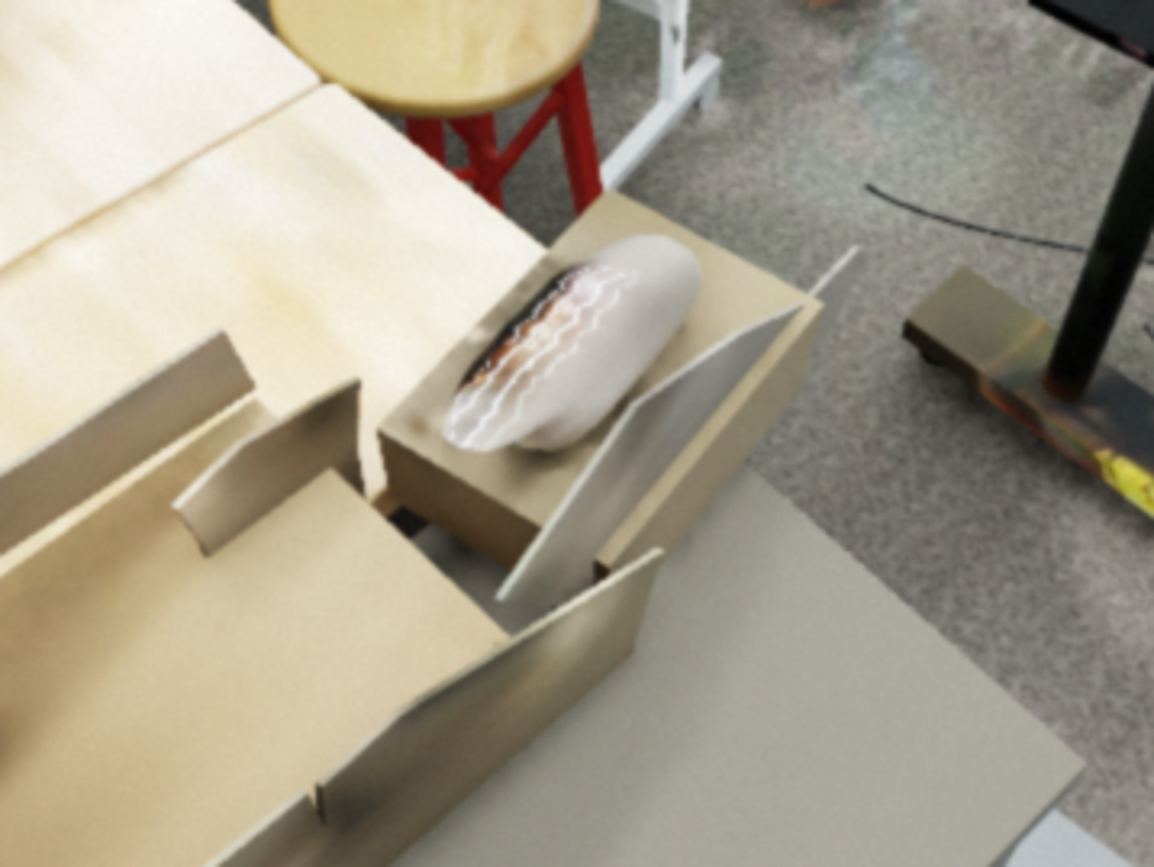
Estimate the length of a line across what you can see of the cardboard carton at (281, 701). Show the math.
True span ≈ 25.1 cm
Opposite edges: (108, 499), (408, 850)
Span in pixels = √((408 − 108)² + (850 − 499)²) = 462 px
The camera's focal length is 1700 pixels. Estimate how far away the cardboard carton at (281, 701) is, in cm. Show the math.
Distance = focal length × true span / span in pixels = 1700 × 25.1 / 462 = 92.4 cm
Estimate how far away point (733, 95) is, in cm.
253.4
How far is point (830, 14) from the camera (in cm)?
264.8
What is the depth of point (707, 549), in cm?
101.3
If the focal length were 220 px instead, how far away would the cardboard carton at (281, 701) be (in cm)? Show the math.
Distance = focal length × true span / span in pixels = 220 × 25.1 / 462 = 12.0 cm
